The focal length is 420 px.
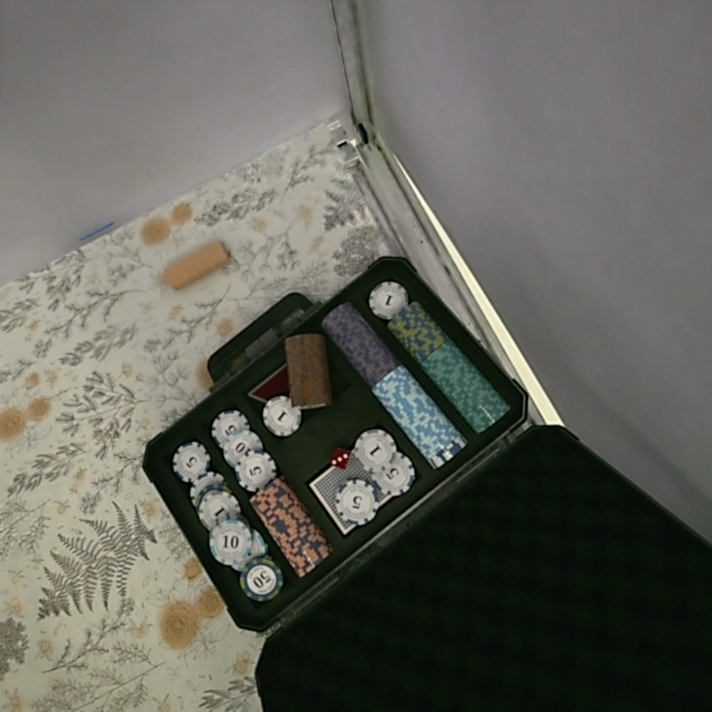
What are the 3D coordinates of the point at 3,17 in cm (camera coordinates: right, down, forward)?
(-26.6, -25.6, 31.6)

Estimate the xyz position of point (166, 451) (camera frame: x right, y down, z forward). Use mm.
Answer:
(-194, 98, 428)

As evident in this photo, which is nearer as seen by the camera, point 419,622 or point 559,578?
point 559,578

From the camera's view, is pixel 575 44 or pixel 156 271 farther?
pixel 156 271

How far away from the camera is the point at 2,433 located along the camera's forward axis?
50.7cm

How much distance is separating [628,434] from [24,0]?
1.895 ft

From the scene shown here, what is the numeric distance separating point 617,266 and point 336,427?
0.266m

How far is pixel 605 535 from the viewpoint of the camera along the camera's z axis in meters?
0.299

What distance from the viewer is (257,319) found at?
45.1cm

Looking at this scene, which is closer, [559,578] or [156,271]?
[559,578]

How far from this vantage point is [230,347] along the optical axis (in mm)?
450

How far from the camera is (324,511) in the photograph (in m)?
0.396

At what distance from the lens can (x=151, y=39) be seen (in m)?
0.372

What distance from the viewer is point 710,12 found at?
0.143 m

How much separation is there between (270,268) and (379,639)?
0.388 metres

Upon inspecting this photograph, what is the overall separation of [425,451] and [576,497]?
12.4 cm

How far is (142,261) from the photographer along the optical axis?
0.525 metres
